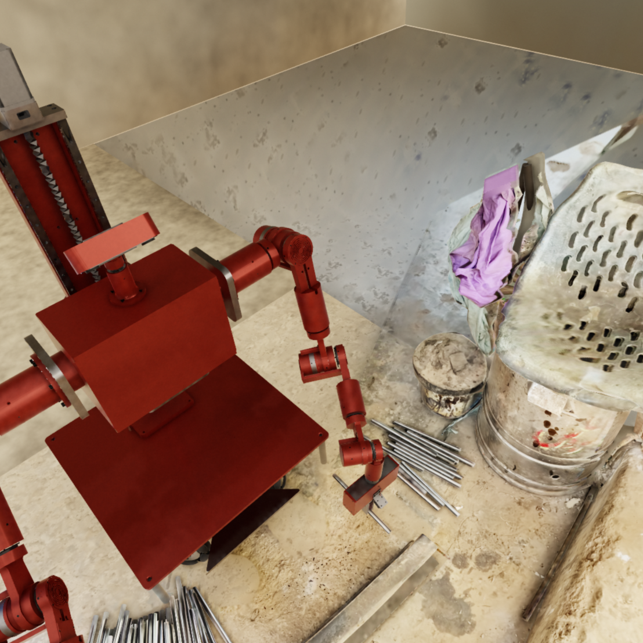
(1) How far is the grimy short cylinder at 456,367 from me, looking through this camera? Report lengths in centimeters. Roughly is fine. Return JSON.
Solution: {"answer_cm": 157}
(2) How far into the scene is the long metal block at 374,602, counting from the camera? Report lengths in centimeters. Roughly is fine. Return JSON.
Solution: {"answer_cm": 122}
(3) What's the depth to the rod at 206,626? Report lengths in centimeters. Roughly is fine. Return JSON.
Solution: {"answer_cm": 128}
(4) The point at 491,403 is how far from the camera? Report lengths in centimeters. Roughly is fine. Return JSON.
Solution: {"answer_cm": 146}
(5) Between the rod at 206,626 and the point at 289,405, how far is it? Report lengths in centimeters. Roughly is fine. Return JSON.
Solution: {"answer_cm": 59}
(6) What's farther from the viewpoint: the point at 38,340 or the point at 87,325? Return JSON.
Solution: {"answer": "point at 38,340"}
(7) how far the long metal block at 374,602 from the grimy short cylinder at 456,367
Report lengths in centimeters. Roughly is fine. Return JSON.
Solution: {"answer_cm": 69}
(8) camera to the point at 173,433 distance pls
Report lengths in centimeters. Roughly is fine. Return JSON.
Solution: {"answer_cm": 142}
